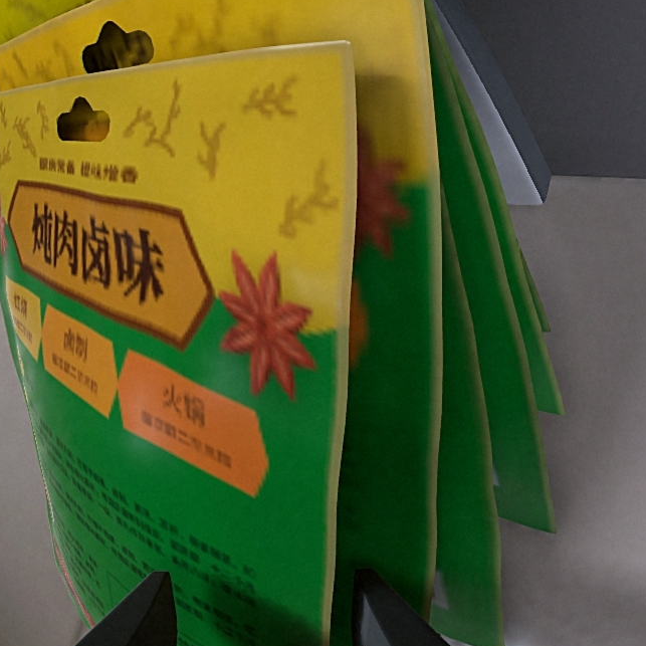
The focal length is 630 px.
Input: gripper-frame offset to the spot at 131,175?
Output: Left: 0.021 m, up: 0.069 m, forward: 0.021 m
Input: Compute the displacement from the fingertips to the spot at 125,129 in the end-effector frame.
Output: Left: 0.022 m, up: 0.077 m, forward: 0.023 m
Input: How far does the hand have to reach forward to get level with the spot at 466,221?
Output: 0.012 m
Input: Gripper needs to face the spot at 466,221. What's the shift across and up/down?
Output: Right: 0.032 m, up: 0.063 m
